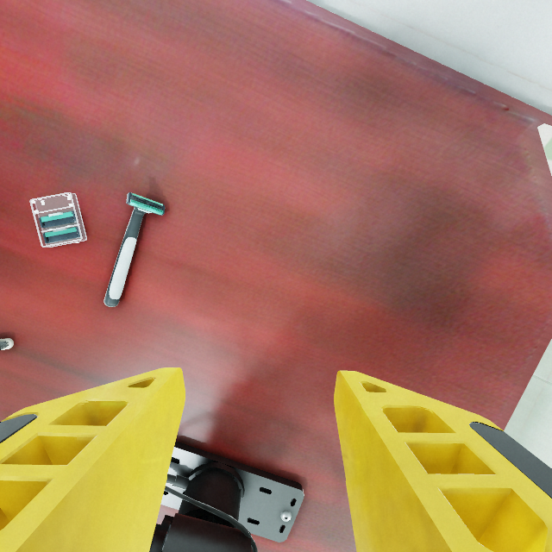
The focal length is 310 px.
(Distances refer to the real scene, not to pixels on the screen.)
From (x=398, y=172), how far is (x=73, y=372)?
0.424 metres

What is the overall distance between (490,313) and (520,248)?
80 mm

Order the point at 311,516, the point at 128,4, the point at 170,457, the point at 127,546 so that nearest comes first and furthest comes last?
the point at 127,546, the point at 170,457, the point at 128,4, the point at 311,516

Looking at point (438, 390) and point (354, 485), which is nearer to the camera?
point (354, 485)

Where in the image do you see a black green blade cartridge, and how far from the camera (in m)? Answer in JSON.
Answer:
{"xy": [151, 208], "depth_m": 0.315}

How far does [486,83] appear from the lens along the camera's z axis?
36.6 cm

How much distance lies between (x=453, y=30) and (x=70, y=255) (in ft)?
1.529

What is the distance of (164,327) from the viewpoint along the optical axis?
34.5 cm

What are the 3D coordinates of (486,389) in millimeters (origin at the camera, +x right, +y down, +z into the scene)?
(246, 133, 362)

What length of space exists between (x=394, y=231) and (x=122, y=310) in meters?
0.314

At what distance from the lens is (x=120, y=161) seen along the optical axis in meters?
0.328

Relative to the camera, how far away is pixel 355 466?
7.4 centimetres

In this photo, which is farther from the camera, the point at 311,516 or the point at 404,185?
the point at 311,516

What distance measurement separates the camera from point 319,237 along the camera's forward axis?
34.1 centimetres

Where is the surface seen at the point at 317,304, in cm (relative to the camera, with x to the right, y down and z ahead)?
(4.7, 3.2, 34.7)

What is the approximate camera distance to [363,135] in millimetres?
333

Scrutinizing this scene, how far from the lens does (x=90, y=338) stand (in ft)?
1.126

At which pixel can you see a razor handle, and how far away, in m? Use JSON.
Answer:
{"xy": [109, 295], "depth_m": 0.325}

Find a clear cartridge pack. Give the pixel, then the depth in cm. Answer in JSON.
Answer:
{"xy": [49, 205], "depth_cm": 32.8}

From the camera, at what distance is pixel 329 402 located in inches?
14.08
